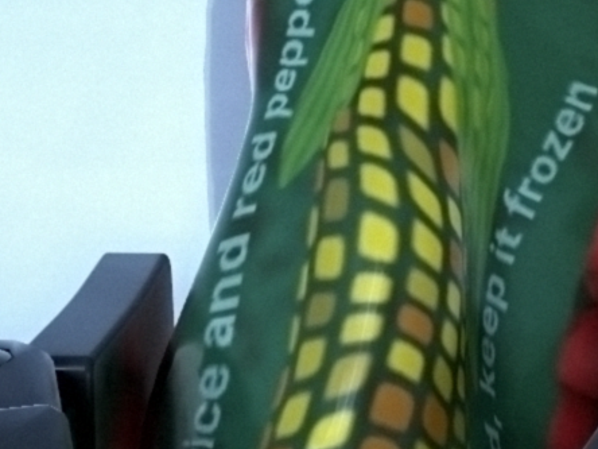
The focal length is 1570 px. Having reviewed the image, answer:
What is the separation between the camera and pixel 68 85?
0.756ft

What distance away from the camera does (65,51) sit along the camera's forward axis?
23.3 centimetres

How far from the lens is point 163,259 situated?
16.9cm

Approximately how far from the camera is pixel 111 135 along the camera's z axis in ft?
0.73

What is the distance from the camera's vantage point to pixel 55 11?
237 mm

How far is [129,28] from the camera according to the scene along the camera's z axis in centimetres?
23.0

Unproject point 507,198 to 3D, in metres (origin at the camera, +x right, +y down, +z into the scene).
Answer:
(0.020, -0.002, 0.154)

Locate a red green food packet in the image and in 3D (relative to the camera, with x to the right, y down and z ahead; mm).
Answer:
[420,136], at (12, -8, 150)

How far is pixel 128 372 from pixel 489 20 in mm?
50

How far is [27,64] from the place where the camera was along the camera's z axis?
235mm

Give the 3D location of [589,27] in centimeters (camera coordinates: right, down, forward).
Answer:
(3.1, -2.1, 16.4)

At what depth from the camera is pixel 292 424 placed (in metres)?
0.14
